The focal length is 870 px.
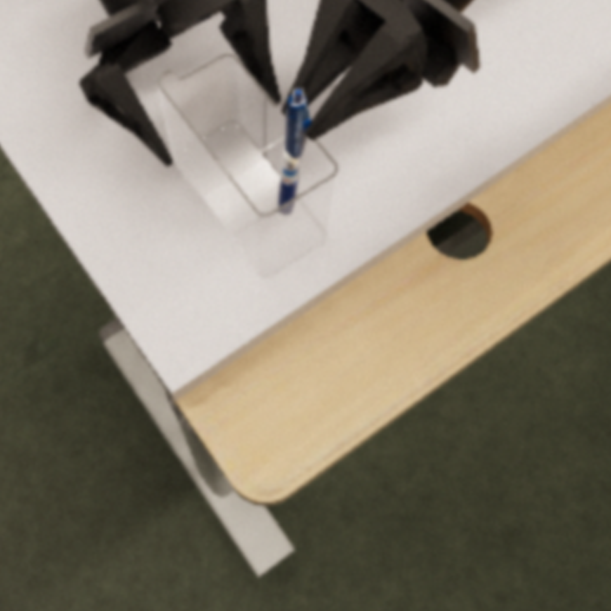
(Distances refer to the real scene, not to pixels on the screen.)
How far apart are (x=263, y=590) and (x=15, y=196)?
0.714 metres

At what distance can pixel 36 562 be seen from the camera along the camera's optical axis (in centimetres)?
116.7

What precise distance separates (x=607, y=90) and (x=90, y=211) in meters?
0.416

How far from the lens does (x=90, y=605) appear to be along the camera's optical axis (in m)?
1.151

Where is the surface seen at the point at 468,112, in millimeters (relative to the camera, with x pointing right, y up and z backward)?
(127, 153, -682)

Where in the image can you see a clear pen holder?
[244, 147]

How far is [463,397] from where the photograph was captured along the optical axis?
1.273 m

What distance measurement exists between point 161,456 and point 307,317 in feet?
2.148

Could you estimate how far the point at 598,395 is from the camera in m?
1.282

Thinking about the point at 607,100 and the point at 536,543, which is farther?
the point at 536,543

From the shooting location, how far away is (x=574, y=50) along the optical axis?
70.7 centimetres

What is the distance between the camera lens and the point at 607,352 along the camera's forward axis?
1306 millimetres

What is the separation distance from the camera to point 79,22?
70.1cm

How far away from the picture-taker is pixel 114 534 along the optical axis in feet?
3.886

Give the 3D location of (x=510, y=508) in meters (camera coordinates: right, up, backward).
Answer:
(0.279, -0.276, -1.219)

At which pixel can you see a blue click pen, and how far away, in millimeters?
[293, 142], 526 millimeters

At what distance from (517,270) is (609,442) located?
693 mm
